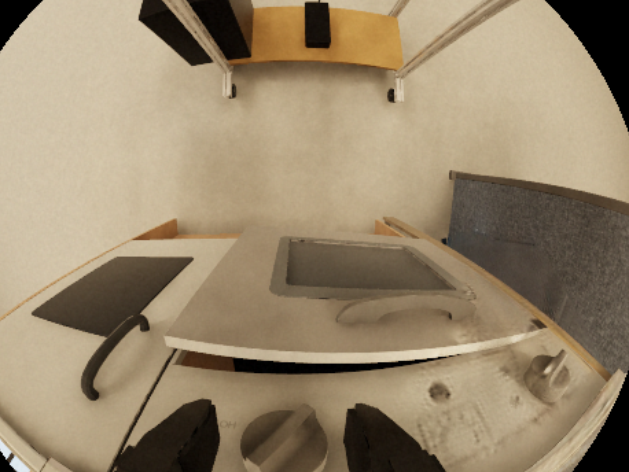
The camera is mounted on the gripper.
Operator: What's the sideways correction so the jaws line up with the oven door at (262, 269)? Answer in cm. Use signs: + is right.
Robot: -2.6
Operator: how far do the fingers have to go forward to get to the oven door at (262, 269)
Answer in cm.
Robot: 16.4
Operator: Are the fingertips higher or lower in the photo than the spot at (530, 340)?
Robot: lower
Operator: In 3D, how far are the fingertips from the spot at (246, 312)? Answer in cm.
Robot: 9.5
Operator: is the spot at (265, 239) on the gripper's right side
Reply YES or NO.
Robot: NO
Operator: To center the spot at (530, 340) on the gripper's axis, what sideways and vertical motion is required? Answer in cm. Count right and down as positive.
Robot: (+21.8, +1.2)
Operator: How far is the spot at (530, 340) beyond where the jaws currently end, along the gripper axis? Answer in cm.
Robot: 5.2
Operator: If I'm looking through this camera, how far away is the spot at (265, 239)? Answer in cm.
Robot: 35.0
